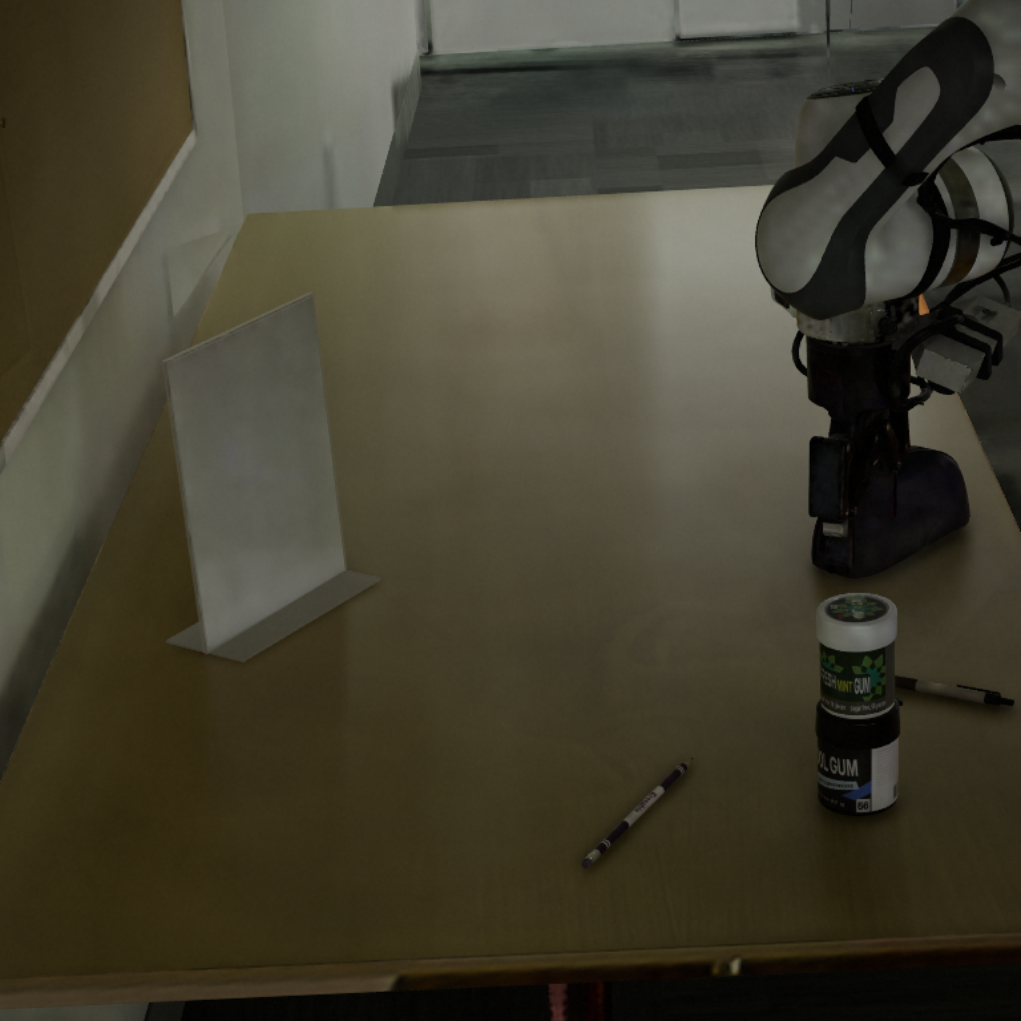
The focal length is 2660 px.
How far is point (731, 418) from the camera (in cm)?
288.4
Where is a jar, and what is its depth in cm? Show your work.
Pixel: (852, 786)
Opposite edges: (817, 777), (898, 777)
Size in the image = 898 - 817 = 81 px
Physical size ≈ 6.1 cm
Distance = focal length · physical size / size in the image = 2660 · 6.1 / 81 = 200.3 cm
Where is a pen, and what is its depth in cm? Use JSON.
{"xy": [952, 690], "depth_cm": 221.7}
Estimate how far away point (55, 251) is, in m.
2.641
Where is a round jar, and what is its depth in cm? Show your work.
Pixel: (840, 690)
Opposite edges: (820, 680), (894, 680)
Size in the image = 894 - 820 = 74 px
Physical size ≈ 5.6 cm
Distance = focal length · physical size / size in the image = 2660 · 5.6 / 74 = 201.3 cm
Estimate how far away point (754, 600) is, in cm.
243.1
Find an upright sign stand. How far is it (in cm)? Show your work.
Pixel: (270, 563)
Opposite edges: (210, 337), (280, 640)
Size in the image = √((280 - 210)² + (640 - 337)²) = 311 px
Physical size ≈ 28.6 cm
Distance = focal length · physical size / size in the image = 2660 · 28.6 / 311 = 244.6 cm
